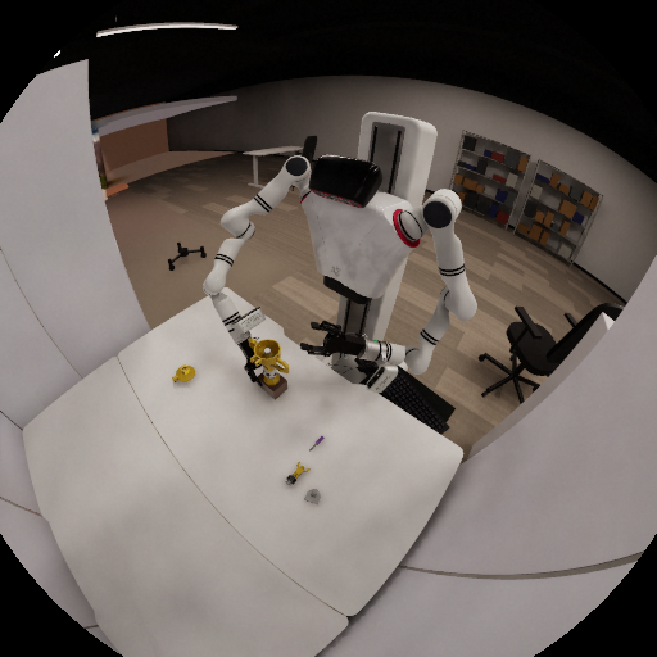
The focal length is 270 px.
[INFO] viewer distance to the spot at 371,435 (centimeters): 74.2
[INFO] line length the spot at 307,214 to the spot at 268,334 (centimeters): 47.0
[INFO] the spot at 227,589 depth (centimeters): 38.9
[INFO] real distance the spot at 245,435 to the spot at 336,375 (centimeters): 35.9
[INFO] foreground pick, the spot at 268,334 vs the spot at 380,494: spot at 380,494
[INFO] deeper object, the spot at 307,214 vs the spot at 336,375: spot at 336,375
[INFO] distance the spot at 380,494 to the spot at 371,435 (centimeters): 18.3
